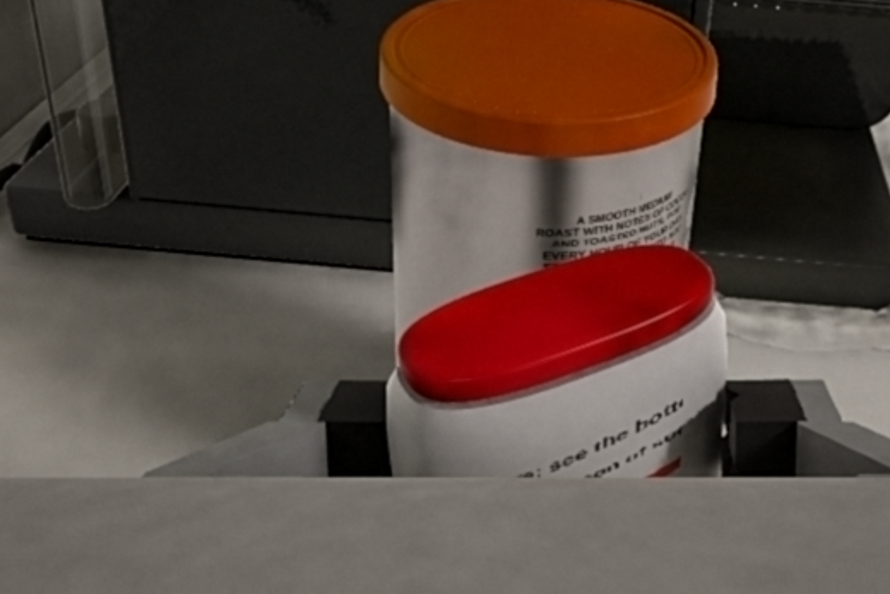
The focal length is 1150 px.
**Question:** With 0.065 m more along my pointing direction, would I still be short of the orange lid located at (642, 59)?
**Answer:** yes

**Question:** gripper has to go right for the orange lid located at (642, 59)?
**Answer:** yes

